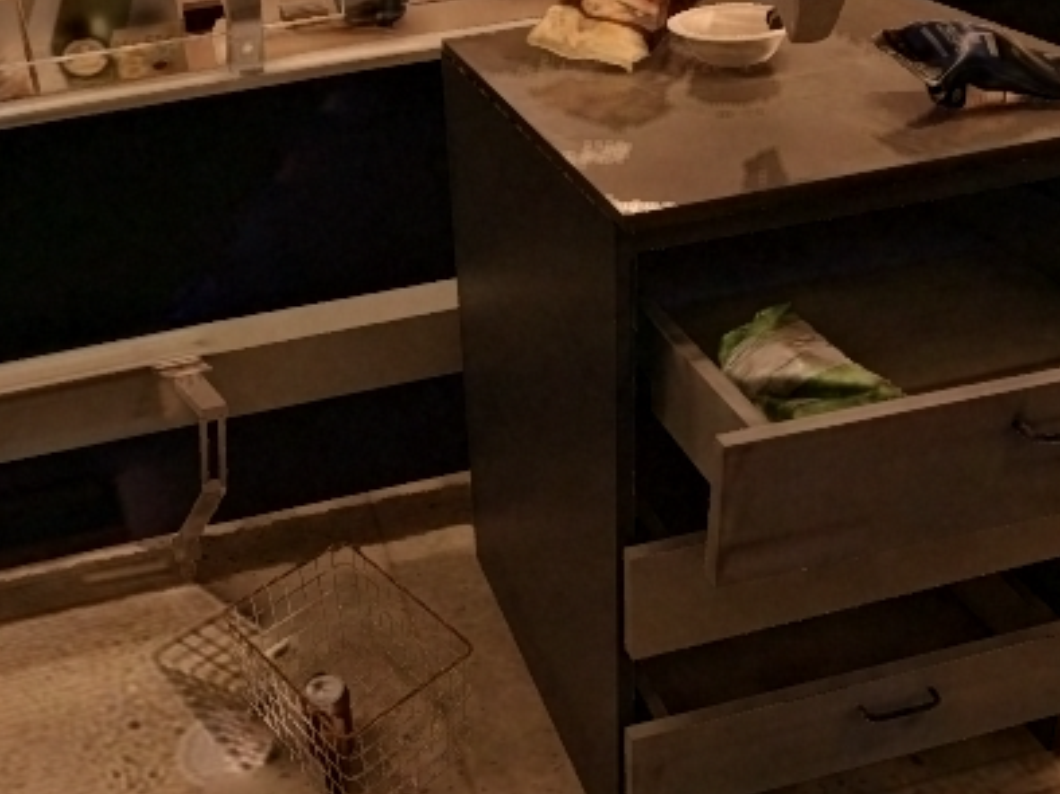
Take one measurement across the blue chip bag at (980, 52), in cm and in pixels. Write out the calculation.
True span ≈ 8.4 cm
Edges: (980, 24), (980, 106)
Span in the image = 106 − 24 = 82 px
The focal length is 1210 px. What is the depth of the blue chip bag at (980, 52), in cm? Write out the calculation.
Distance from the camera = focal length × true span / span in the image = 1210 × 8.4 / 82 = 124.0 cm
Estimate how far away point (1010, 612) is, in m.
1.520
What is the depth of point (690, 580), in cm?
126.0
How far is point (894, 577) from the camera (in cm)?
132.3
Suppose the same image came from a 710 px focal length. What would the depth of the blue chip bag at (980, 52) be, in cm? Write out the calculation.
Distance from the camera = focal length × true span / span in the image = 710 × 8.4 / 82 = 72.7 cm
